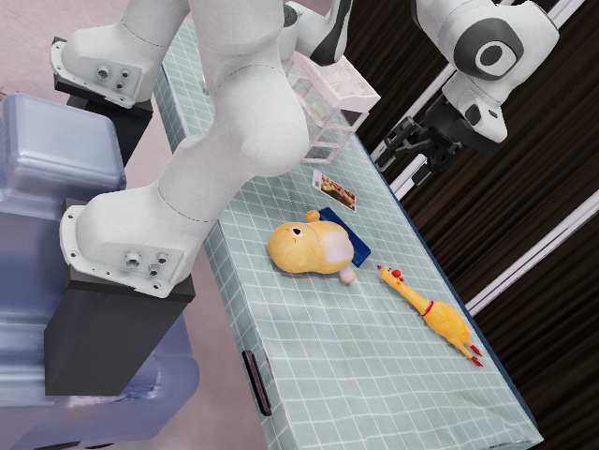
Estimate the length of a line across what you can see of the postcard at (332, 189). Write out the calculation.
Real size ≈ 13.9 cm
Edges: (312, 177), (355, 203)
Size in pixels = √((355 − 312)² + (203 − 177)²) = 50 px
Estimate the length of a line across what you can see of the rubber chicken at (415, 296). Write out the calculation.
Real size ≈ 25.8 cm
Edges: (382, 269), (469, 340)
Size in pixels = √((469 − 382)² + (340 − 269)²) = 112 px
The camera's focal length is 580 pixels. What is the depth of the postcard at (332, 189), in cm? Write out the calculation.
Distance from the camera = focal length × real size / size in pixels = 580 × 13.9 / 50 = 161.2 cm
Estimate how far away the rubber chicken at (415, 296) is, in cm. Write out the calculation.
Distance from the camera = focal length × real size / size in pixels = 580 × 25.8 / 112 = 133.6 cm
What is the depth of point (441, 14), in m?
0.827
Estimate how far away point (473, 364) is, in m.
1.332
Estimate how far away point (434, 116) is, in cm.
92.9
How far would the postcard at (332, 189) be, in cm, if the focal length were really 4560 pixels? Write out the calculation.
Distance from the camera = focal length × real size / size in pixels = 4560 × 13.9 / 50 = 1267.7 cm
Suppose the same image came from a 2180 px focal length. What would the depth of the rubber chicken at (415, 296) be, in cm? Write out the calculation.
Distance from the camera = focal length × real size / size in pixels = 2180 × 25.8 / 112 = 502.2 cm
